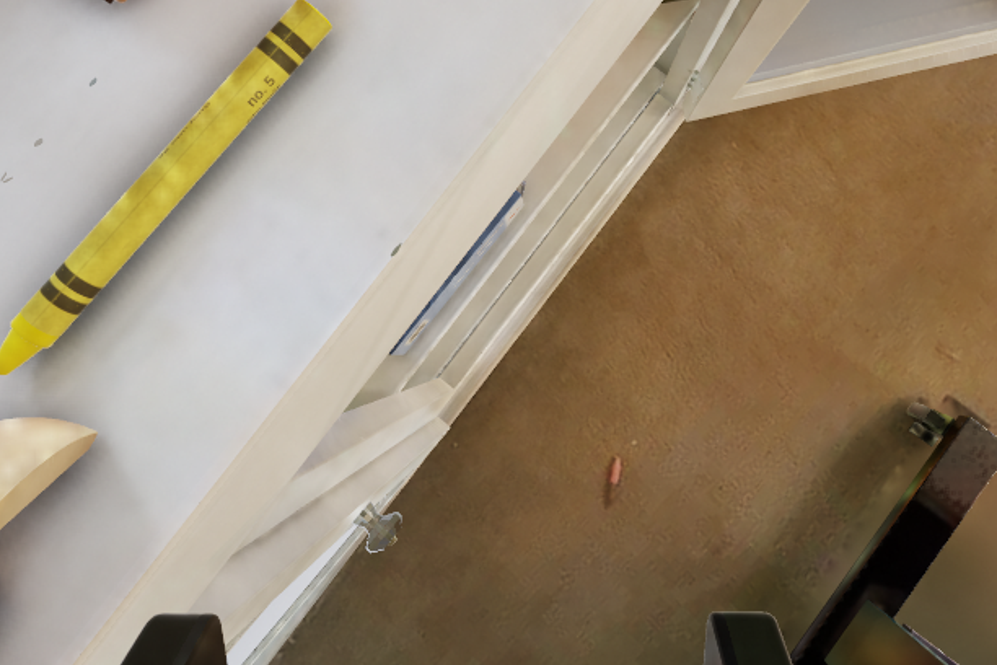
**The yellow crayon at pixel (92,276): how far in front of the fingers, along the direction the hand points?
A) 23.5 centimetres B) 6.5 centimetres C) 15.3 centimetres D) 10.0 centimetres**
B)

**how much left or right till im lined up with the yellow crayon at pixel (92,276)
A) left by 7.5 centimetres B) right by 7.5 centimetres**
A)

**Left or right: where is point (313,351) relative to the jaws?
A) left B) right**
A)

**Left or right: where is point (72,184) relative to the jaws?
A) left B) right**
A)

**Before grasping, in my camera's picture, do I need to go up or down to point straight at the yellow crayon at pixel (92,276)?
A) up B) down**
A)

